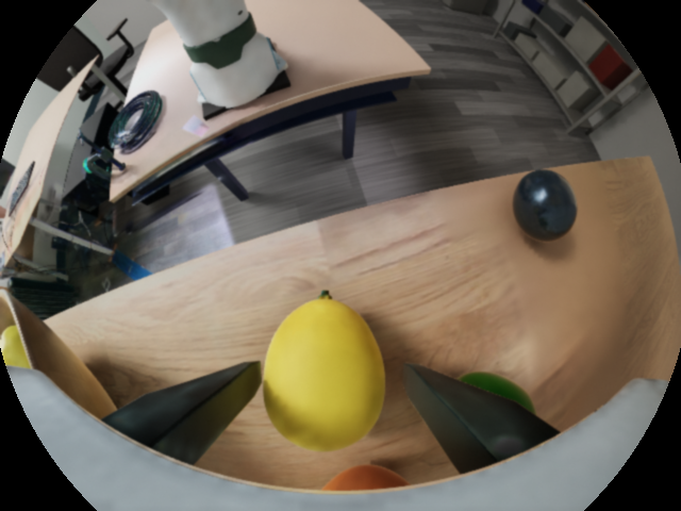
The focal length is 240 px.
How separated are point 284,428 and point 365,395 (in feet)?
0.14

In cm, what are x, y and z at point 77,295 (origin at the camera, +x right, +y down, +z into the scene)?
(-181.8, 27.6, 94.5)

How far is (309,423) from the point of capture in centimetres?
8.8

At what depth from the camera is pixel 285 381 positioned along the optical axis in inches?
3.77

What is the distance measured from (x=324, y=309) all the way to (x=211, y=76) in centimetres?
40.8

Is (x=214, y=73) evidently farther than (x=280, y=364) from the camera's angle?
Yes

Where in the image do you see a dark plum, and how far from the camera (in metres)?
[545, 216], 0.124 metres

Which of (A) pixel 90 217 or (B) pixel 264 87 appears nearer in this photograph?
(B) pixel 264 87

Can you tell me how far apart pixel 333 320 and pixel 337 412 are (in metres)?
0.04

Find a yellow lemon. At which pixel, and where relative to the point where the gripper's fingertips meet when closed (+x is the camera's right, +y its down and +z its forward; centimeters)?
(341,372), offset (0.5, -2.0, -3.2)

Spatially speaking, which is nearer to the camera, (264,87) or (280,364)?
(280,364)

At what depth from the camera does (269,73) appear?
0.33 m

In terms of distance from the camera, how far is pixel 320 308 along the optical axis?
11.7 cm

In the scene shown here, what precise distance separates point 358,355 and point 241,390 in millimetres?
58

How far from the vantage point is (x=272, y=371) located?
102 mm

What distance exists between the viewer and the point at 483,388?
0.364 feet

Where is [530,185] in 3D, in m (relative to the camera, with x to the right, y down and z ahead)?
(0.135, -0.049, 0.130)

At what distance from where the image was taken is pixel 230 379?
89mm

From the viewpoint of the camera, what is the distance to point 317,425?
8.8cm
